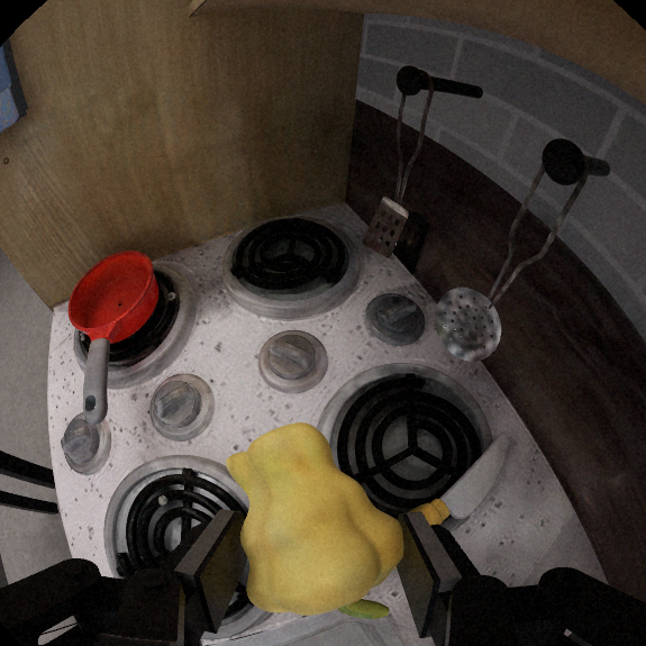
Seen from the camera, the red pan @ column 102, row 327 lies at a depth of 186 mm.
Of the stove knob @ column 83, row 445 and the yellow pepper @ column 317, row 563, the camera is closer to the yellow pepper.
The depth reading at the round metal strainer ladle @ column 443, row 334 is 181 mm.
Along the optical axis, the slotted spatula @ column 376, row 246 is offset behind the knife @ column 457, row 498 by 68 mm.
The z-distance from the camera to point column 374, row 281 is 284 mm.
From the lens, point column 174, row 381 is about 206 mm away.
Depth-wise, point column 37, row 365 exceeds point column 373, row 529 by 758 mm.
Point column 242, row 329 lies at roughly 247 mm from the camera.
